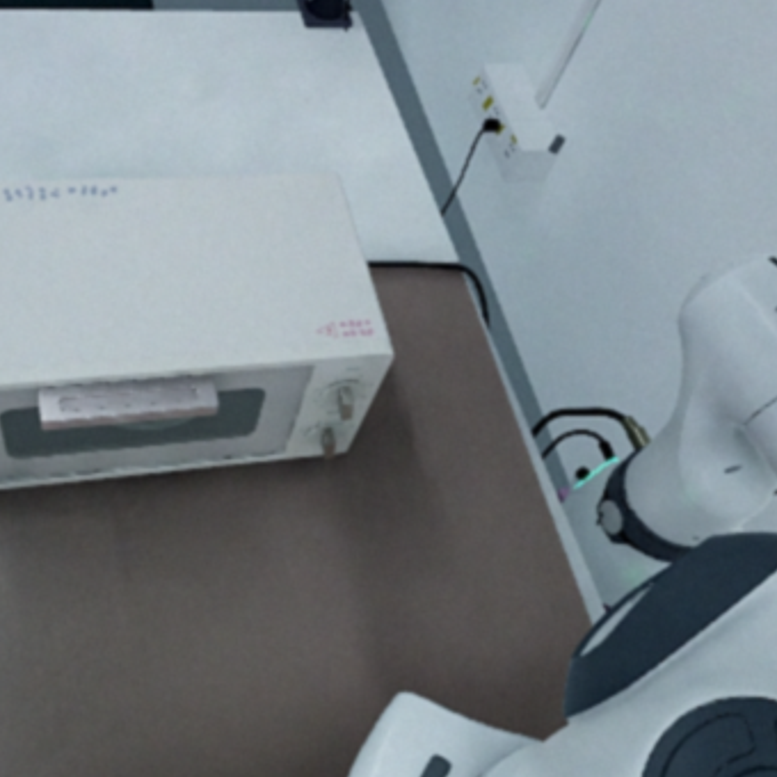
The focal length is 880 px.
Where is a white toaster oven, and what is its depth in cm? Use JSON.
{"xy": [83, 323], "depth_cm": 67.6}
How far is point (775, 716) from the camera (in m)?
0.243
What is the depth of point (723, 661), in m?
0.275
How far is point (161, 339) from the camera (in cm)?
67.9
